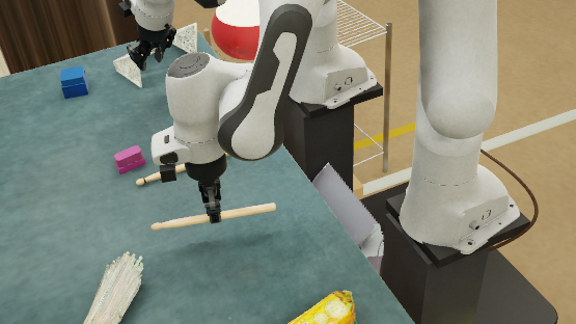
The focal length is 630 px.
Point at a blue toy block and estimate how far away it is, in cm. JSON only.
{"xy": [73, 85], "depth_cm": 165.9}
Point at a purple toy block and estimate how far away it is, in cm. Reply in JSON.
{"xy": [127, 161], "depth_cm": 140.3}
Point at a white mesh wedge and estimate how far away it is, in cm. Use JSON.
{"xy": [121, 62], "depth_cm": 171.8}
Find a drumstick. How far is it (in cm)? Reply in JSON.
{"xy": [235, 211], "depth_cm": 119.2}
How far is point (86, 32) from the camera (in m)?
2.191
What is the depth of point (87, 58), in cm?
183.8
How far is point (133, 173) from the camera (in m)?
1.411
